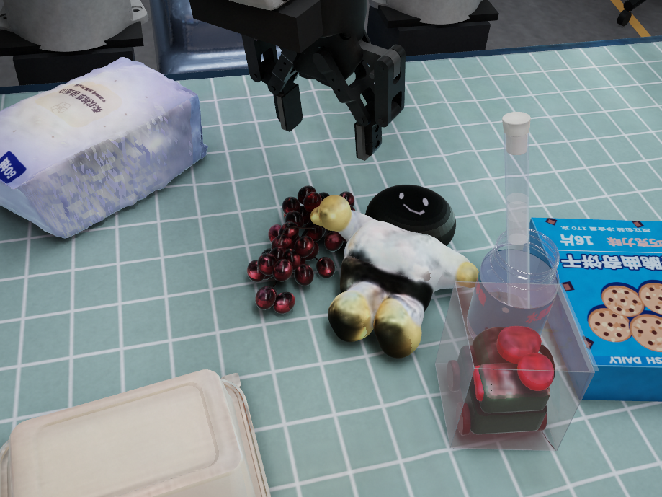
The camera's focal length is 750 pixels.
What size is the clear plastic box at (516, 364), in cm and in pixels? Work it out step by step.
Physical span ≈ 12.9 cm
Edges: (515, 450), (518, 282)
Span in pixels = √((518 - 515)² + (450 - 282)²) = 168 px
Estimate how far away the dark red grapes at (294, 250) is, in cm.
70.1
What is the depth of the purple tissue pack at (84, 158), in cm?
70.1
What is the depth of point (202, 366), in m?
0.61
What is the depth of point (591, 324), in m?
0.61
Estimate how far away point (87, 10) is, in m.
0.91
